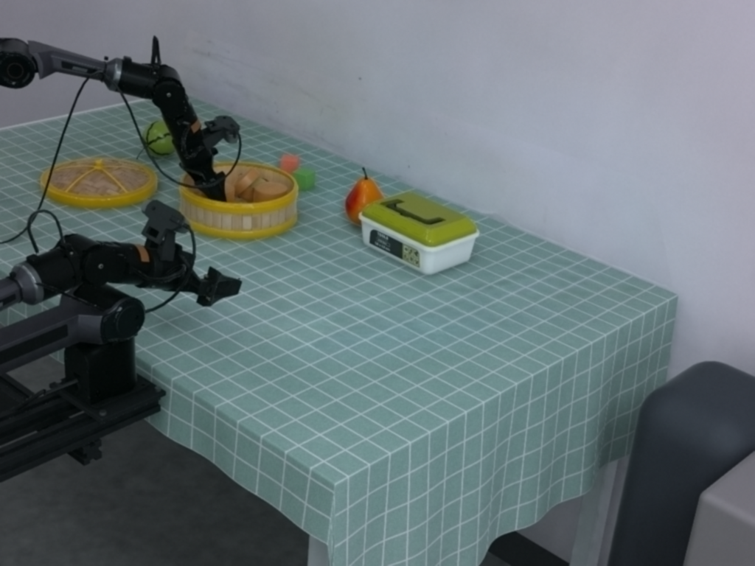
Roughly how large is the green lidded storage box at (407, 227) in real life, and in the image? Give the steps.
Physical size ≈ 20.8 cm
Opposite edges: (363, 208), (470, 256)
Size in the image = √((470 − 363)² + (256 − 208)²) = 117 px
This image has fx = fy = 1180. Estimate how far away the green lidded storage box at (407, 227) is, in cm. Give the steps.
Distance = focal length × physical size / size in the image = 1180 × 20.8 / 117 = 209.8 cm
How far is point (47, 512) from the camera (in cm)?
255.8
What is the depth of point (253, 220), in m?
2.101
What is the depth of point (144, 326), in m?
1.796
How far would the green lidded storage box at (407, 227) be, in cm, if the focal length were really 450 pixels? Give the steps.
Distance = focal length × physical size / size in the image = 450 × 20.8 / 117 = 80.0 cm
